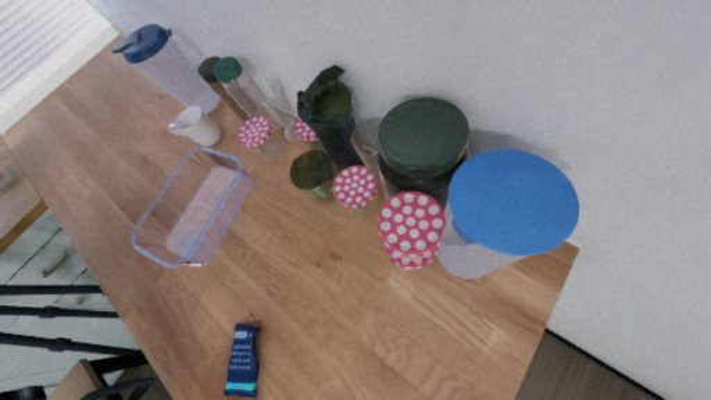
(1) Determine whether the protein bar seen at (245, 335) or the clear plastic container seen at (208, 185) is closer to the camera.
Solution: The protein bar is nearer the lens.
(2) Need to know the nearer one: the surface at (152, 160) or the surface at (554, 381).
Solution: That would be the surface at (152, 160).
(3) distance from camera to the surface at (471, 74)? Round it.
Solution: Around 28cm.
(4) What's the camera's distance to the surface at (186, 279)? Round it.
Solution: Somewhere near 56cm.
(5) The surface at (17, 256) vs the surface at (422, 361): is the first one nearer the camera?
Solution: no
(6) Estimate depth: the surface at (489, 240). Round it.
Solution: Somewhere near 23cm.
